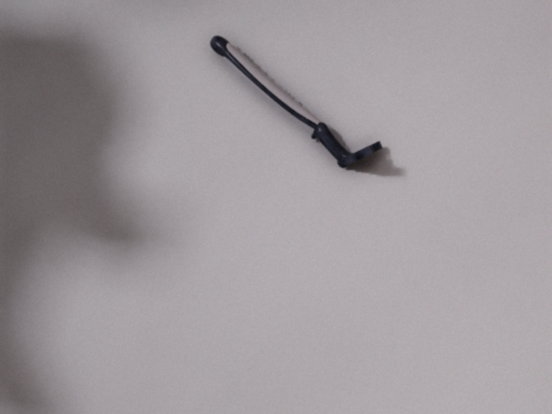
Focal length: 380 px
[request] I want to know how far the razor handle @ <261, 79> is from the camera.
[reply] Somewhere near 21.0 cm.
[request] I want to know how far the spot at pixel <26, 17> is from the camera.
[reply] Somewhere near 23.8 cm.
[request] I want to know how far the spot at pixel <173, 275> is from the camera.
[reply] Somewhere near 19.8 cm.
